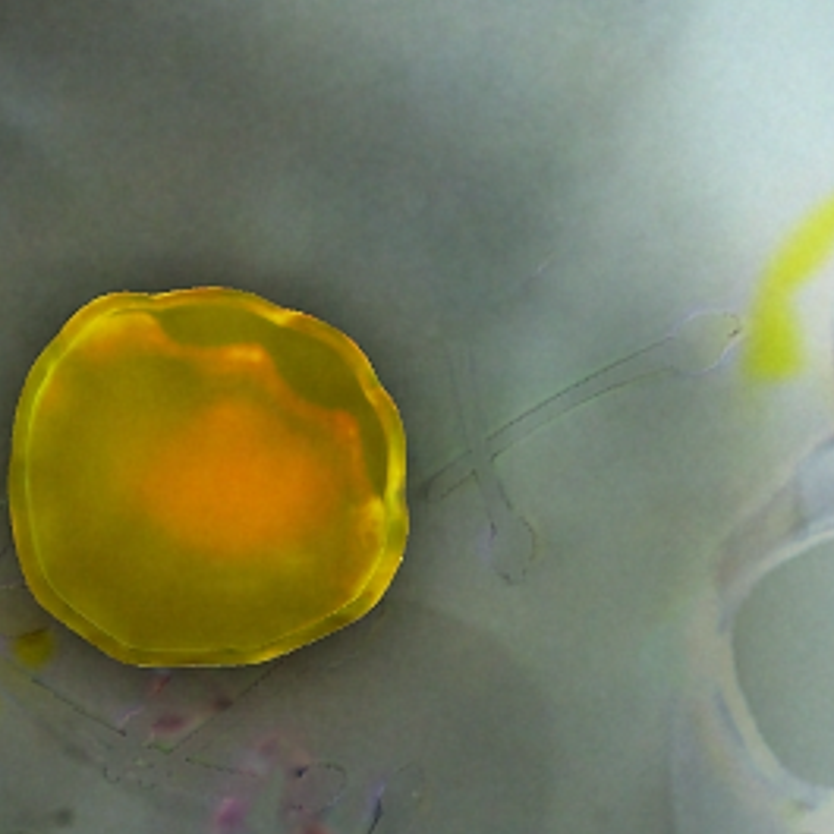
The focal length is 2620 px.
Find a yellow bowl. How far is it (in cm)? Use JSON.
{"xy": [162, 530], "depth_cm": 39.7}
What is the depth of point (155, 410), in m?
0.399
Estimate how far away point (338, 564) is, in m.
0.392
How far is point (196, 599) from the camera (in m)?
0.393
